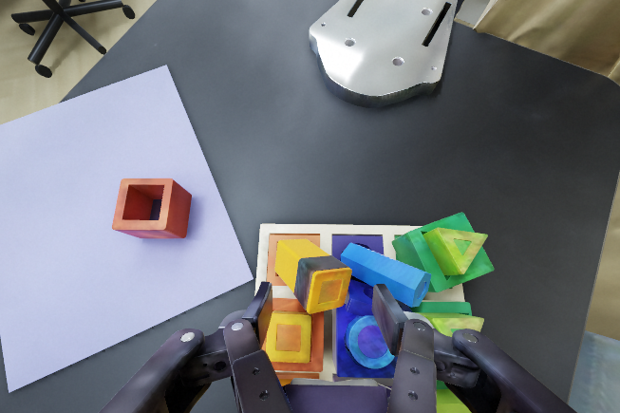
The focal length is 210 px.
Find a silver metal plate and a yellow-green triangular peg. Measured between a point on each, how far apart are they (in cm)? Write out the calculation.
Silver metal plate: pixel (351, 35), depth: about 28.7 cm
Yellow-green triangular peg: pixel (458, 257), depth: about 16.0 cm
Gap in the image plane: about 29.6 cm
Depth gap = 28.7 - 16.0 = 12.7 cm
Total distance = sqrt(gap in the image plane^2 + depth gap^2) = sqrt(29.6^2 + 12.7^2) = 32.2 cm
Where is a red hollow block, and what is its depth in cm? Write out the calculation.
Position in the image: (132, 202)
Edges: (151, 178), (151, 238)
Apparent size = 238 - 178 = 60 px
Physical size: about 6.3 cm
Distance from the camera = focal length * physical size / apparent size = 210 * 6.3 / 60 = 22.1 cm
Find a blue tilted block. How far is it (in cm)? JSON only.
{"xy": [400, 274], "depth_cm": 16.9}
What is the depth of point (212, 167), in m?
0.265
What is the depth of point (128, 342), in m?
0.220
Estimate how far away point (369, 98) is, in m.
0.268
